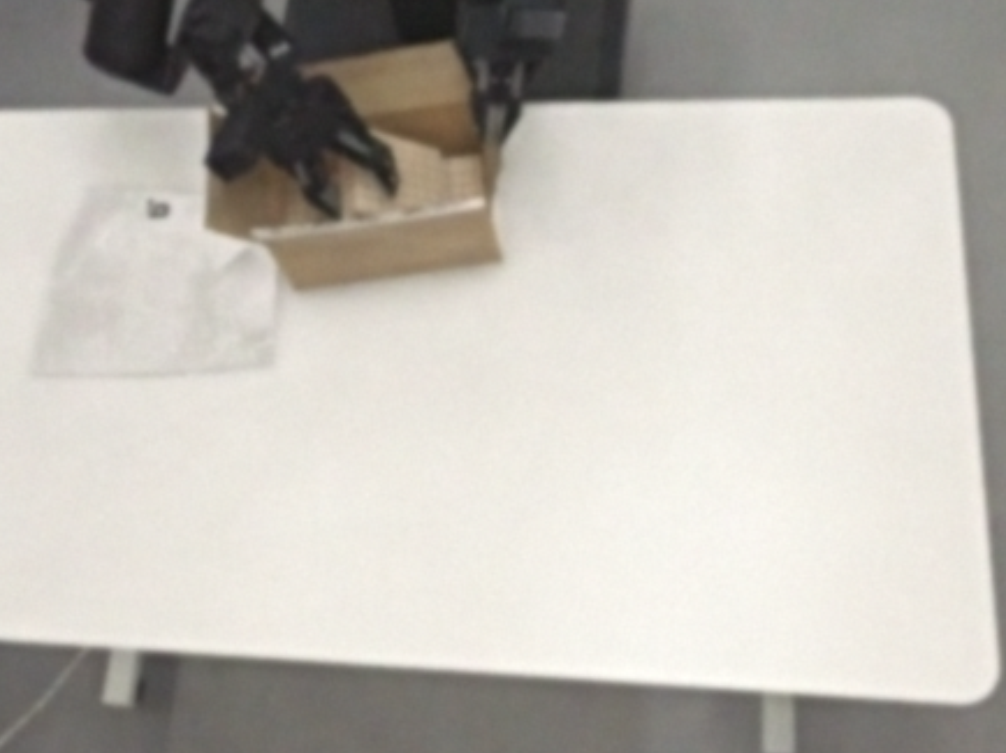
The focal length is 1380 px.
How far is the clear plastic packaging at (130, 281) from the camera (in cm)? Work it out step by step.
Actual size: about 25.3 cm
Opposite edges: (49, 281), (275, 281)
Apparent size = 275 - 49 = 226 px
Depth = focal length * actual size / apparent size = 1380 * 25.3 / 226 = 154.5 cm
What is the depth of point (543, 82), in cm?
216.3
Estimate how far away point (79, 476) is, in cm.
139.9
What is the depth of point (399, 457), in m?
1.348
